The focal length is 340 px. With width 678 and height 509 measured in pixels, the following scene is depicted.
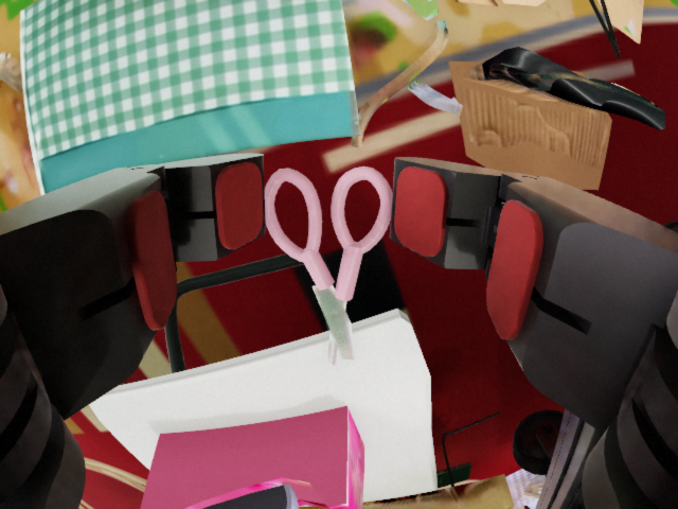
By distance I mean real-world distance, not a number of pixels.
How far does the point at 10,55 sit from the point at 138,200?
543 mm

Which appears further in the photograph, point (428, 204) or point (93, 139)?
point (93, 139)

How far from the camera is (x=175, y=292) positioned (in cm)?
9.4

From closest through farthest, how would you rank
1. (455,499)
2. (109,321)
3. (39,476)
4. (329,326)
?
(39,476), (109,321), (329,326), (455,499)

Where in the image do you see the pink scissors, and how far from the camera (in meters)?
(350,261), 0.168 meters

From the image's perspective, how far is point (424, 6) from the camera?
31.0 cm

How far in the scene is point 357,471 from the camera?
21.9 centimetres

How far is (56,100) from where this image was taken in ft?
0.729

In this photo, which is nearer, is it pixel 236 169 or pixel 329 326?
pixel 236 169

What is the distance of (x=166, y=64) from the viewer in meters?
0.228

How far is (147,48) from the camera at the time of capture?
22.0 centimetres

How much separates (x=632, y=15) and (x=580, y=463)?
0.631 m

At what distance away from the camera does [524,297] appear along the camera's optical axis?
7.0 centimetres

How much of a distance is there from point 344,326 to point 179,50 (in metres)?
0.252

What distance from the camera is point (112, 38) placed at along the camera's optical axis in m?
0.210

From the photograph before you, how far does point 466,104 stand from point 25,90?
49.3 centimetres

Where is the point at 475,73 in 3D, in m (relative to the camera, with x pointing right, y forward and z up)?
(0.154, 0.326, 0.204)

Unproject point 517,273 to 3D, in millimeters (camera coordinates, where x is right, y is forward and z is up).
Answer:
(43, 74, -4)
